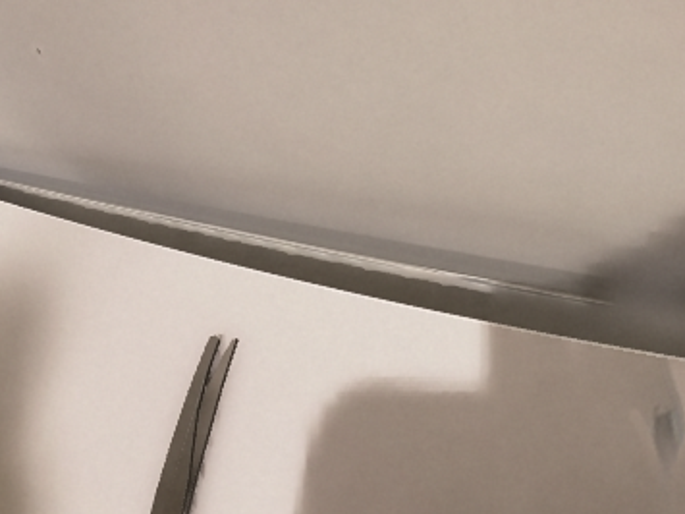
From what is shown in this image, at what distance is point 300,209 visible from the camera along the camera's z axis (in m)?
0.285

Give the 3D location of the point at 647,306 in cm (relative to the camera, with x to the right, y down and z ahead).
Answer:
(13.4, 2.3, 22.9)

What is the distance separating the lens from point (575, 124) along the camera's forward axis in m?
0.158

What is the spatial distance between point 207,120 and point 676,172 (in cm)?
19.1

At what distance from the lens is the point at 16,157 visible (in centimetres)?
42.3

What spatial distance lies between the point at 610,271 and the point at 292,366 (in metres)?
0.136

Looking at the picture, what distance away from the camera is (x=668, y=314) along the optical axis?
227 mm

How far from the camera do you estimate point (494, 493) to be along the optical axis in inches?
6.90

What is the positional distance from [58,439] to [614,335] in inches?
11.17

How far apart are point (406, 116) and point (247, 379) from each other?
12.2 centimetres

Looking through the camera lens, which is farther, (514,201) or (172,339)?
(172,339)

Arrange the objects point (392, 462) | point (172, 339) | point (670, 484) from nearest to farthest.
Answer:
point (670, 484)
point (392, 462)
point (172, 339)

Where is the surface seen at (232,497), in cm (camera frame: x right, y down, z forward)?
(-4.6, 9.1, 20.9)

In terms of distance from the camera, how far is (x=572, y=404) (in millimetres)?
181

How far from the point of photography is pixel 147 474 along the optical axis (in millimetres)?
227

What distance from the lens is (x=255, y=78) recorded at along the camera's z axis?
0.207m

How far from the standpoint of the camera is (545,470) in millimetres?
173

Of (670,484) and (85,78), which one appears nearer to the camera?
(670,484)

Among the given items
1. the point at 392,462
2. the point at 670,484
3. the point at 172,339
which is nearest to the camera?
the point at 670,484

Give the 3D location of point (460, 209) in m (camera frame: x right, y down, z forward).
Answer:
(0.047, -0.019, 0.226)

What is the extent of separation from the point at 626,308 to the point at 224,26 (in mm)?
206

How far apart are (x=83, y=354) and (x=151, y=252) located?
64 millimetres
